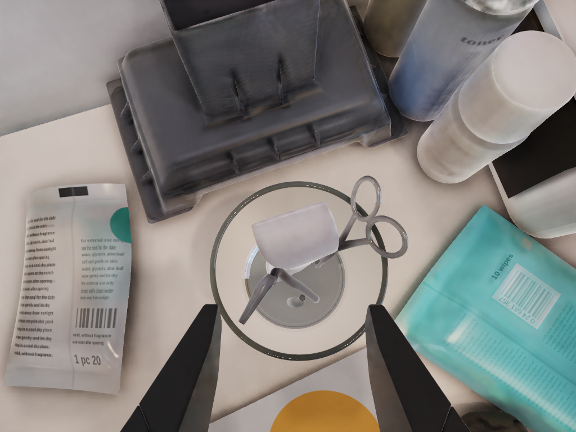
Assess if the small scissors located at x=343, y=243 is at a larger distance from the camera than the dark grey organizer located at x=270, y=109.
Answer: no
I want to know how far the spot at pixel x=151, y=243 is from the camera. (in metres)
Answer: ~0.291 m
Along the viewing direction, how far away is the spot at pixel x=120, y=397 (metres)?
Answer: ~0.274 m
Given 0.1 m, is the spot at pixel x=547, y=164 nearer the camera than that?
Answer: no
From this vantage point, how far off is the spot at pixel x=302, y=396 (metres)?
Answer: ~0.270 m
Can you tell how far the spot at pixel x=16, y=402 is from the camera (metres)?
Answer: ~0.273 m
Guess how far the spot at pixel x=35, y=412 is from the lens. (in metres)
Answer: ~0.272 m
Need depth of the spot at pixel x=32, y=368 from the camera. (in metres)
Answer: ~0.266 m
